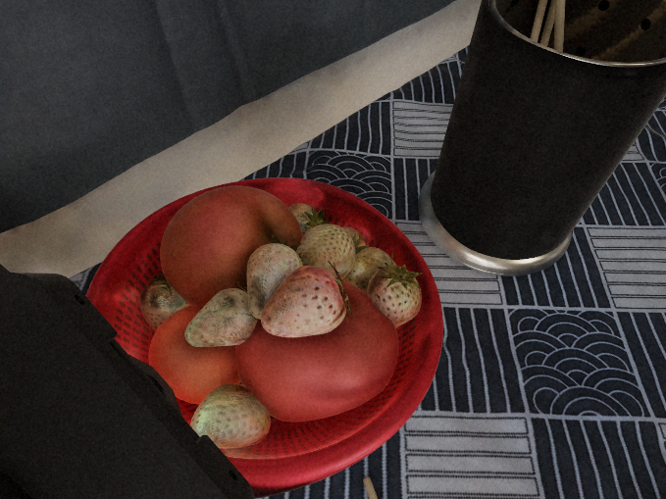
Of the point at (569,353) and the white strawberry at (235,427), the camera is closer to the white strawberry at (235,427).
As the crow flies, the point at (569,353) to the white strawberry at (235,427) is 22.3 cm.
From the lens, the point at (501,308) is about 30.5 cm away.
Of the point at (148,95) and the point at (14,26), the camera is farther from the point at (148,95).
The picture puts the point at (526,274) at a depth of 32.1 cm.
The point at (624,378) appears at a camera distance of 27.6 cm.
